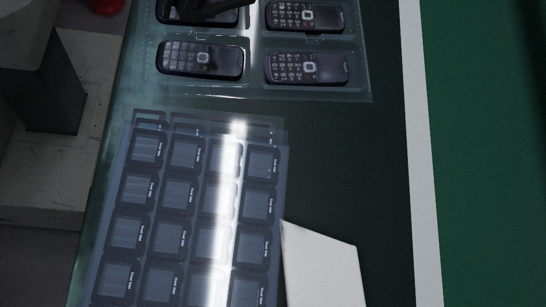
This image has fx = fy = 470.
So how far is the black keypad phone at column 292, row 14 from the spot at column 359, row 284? Approx. 397 millimetres.
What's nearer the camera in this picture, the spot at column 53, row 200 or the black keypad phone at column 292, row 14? The black keypad phone at column 292, row 14.
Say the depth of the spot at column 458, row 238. Approx. 609 millimetres.
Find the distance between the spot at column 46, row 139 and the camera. Approx. 1138 millimetres.
